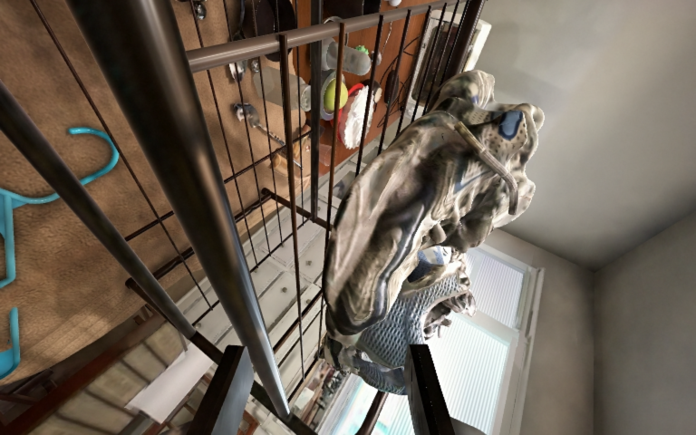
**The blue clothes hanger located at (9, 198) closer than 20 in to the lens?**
Yes.

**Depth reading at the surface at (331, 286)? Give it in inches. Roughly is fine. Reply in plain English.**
Measured from the camera, the surface at (331, 286) is 5 in away.

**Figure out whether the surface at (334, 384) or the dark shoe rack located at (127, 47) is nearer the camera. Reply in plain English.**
Between the dark shoe rack located at (127, 47) and the surface at (334, 384), the lens is nearest to the dark shoe rack located at (127, 47).

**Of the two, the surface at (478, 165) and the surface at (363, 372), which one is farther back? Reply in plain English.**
Comparing how far the surface at (478, 165) and the surface at (363, 372) are from the camera, the farther is the surface at (363, 372).

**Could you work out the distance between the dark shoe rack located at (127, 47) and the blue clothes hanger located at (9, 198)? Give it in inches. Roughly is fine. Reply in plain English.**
The real-world distance between the dark shoe rack located at (127, 47) and the blue clothes hanger located at (9, 198) is approximately 14 in.

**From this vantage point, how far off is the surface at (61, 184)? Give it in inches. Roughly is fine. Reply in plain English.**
From the lens, the surface at (61, 184) is about 7 in away.

